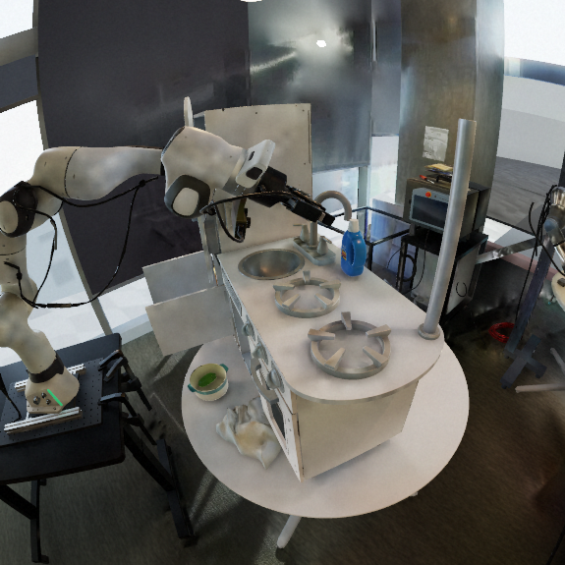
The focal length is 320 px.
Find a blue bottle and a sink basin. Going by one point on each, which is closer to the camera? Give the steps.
Blue bottle: pixel (352, 242), depth ~ 65.1 cm
Sink basin: pixel (272, 265), depth ~ 83.6 cm
Compare the depths: 65.1 < 83.6
Closer: blue bottle
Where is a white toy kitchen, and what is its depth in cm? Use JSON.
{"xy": [352, 383], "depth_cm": 44.7}
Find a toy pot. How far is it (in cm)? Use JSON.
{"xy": [221, 388], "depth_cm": 94.7}
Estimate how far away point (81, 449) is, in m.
0.653
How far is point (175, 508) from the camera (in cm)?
114.5
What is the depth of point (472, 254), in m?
2.157
